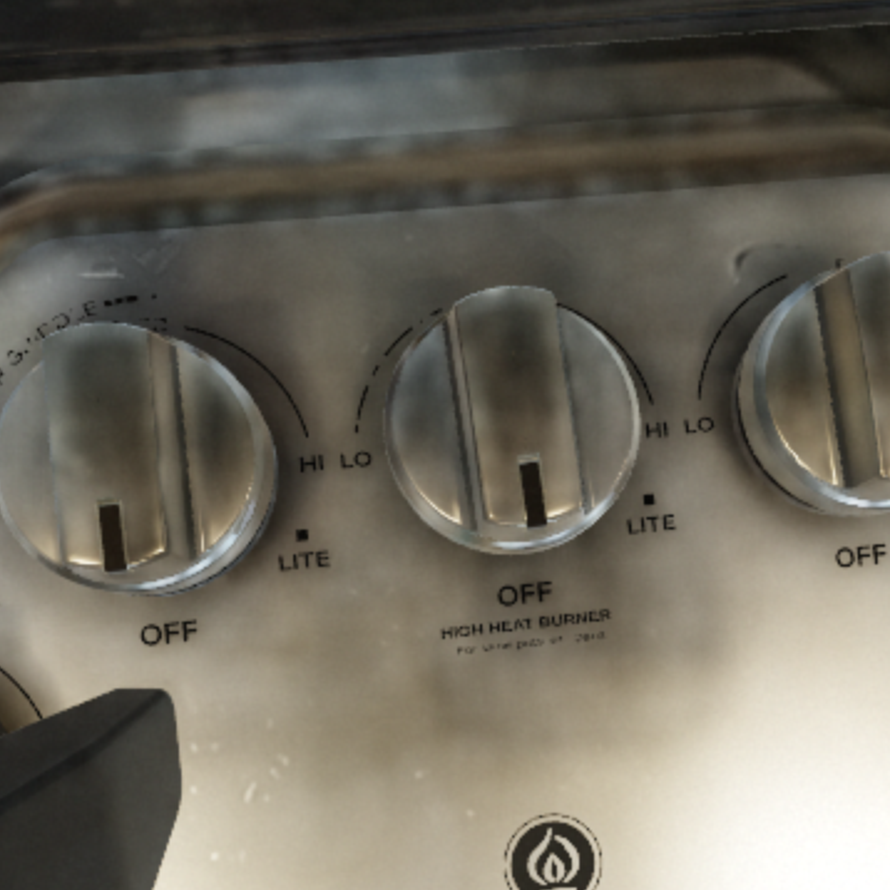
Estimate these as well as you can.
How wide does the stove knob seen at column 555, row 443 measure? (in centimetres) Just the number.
4.2
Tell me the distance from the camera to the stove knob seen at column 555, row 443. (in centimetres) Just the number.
20.3
